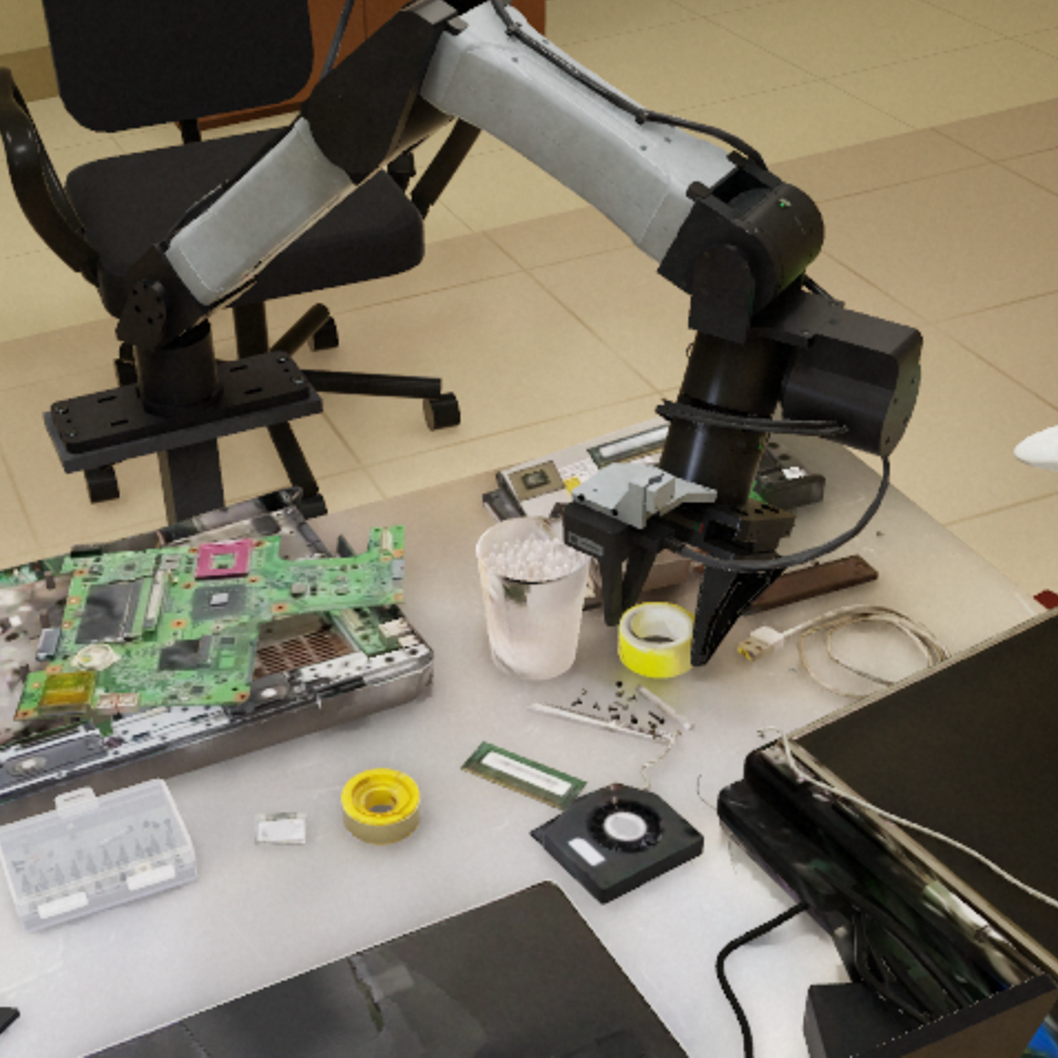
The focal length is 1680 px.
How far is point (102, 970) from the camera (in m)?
0.876
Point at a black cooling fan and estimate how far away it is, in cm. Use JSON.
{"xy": [618, 853], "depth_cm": 89.9}
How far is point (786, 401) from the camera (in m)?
0.953
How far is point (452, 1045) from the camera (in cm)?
80.1
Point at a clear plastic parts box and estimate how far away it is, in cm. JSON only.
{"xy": [76, 862], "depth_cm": 90.7}
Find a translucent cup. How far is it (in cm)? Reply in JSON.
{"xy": [532, 634], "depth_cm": 101.3}
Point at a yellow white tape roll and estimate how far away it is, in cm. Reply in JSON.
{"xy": [654, 654], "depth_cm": 102.1}
